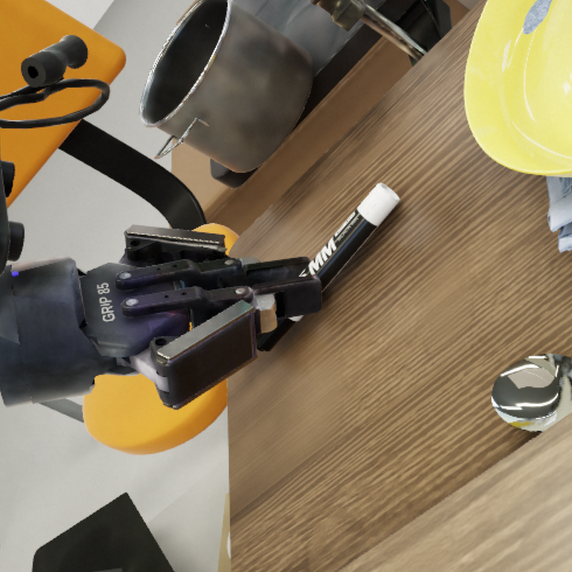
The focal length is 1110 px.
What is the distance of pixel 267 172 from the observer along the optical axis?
1.80m

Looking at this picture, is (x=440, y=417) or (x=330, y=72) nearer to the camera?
(x=440, y=417)

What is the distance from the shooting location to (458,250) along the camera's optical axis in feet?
1.77

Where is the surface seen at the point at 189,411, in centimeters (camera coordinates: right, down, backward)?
(-10.5, 13.7, -122.2)

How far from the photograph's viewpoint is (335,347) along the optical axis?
0.59m

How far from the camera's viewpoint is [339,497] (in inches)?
20.78

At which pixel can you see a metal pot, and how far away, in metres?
(209, 69), 0.636 metres

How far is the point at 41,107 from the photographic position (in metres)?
1.42

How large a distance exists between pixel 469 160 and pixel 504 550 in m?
0.34

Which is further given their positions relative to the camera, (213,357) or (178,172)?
(178,172)

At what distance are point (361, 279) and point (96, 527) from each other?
152.8 cm

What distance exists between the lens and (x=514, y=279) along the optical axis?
0.50m

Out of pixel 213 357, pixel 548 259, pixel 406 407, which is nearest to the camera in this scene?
pixel 548 259

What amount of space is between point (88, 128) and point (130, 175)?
96 mm

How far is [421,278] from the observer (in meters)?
0.55

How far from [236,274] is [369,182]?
9.4 cm

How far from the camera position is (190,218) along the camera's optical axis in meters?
1.57

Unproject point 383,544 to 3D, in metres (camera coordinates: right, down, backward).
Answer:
(0.024, 0.065, -0.283)
